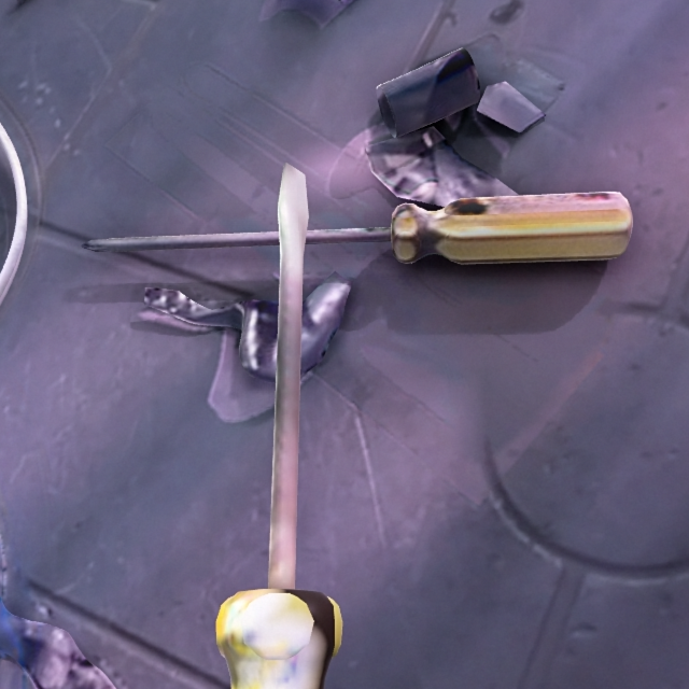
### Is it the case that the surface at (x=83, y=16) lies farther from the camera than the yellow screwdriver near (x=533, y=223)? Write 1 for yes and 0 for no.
1

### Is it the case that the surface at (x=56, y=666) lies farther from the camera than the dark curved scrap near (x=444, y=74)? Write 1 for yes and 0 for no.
0

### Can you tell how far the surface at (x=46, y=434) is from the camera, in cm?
20

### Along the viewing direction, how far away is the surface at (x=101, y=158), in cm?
24

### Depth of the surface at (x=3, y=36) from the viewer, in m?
0.27

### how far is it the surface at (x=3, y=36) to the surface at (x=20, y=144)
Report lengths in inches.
2

